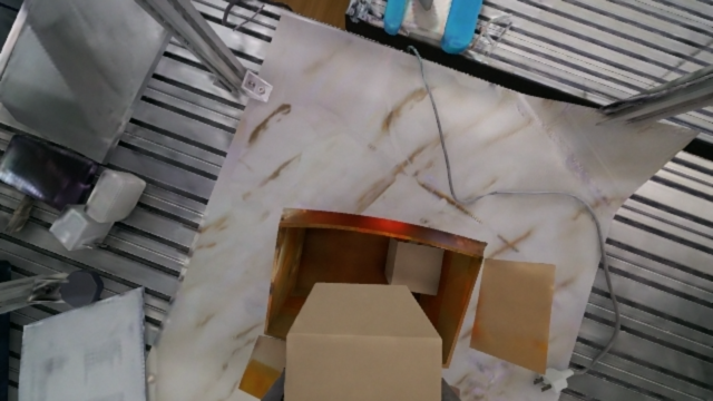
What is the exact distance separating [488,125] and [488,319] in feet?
0.95

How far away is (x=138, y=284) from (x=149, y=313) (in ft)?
0.17

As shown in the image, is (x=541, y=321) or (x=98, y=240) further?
(x=98, y=240)

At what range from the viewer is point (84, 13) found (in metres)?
0.34

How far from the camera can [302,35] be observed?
35.2 cm

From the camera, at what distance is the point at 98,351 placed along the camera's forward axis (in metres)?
0.33

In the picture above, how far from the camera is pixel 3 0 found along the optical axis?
934 mm

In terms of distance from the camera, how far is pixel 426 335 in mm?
85

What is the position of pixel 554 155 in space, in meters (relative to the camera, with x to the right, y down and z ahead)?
(0.315, -0.072, 0.346)

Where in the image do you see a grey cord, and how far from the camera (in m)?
[614,338], 0.320 m

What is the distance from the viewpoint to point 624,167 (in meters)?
0.32

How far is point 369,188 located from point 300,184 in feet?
0.36

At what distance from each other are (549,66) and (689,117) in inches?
10.70

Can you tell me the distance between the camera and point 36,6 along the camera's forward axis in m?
0.34

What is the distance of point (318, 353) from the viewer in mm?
83

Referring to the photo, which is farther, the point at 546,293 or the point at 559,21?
the point at 559,21

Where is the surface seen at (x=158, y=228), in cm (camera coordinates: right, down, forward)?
(-30.9, 4.4, 34.0)

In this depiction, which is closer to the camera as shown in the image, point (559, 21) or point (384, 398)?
point (384, 398)
